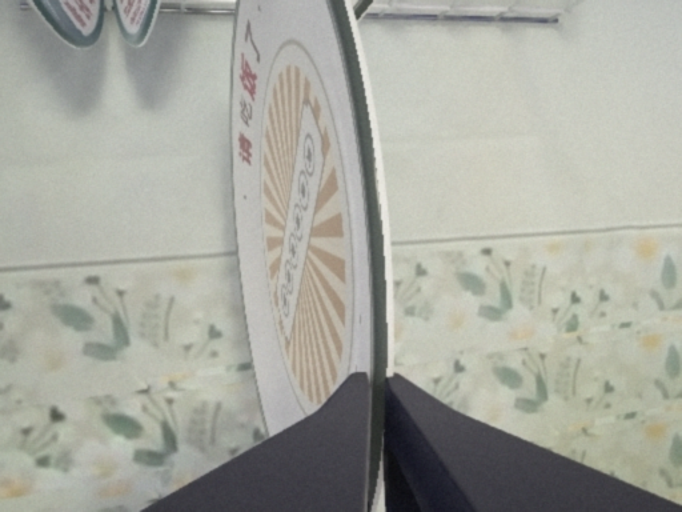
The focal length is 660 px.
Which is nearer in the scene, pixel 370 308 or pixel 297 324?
pixel 370 308

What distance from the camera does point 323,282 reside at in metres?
0.174

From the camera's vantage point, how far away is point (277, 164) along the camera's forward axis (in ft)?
0.712

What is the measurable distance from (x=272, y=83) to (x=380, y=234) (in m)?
0.117

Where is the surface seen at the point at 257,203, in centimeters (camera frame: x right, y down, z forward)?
(-3.3, -2.1, 25.7)

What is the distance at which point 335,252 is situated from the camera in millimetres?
161

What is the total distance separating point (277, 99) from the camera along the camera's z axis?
208mm

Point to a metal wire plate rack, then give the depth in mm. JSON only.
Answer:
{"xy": [425, 7], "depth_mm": 358}

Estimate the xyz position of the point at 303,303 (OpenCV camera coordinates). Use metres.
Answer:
(-0.012, 0.014, 0.199)

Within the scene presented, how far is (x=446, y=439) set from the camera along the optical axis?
7.5 cm

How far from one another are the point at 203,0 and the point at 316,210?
7.97 inches

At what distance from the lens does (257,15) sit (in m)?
0.208

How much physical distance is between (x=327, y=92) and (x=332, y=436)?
0.098 m

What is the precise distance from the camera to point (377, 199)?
0.369ft

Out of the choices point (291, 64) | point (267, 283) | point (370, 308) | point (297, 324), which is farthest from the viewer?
point (267, 283)

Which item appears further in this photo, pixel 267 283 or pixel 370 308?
pixel 267 283

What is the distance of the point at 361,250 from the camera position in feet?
0.408

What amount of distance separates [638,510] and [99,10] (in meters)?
0.315
